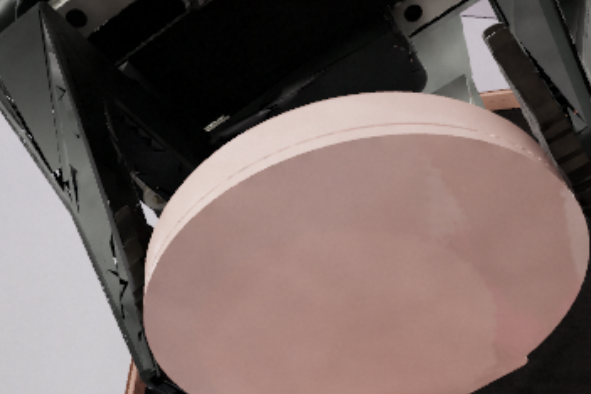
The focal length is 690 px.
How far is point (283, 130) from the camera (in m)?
0.073
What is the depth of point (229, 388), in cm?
9.7
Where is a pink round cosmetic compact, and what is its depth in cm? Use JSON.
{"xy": [312, 308], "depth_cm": 8.8}
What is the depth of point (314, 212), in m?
0.076
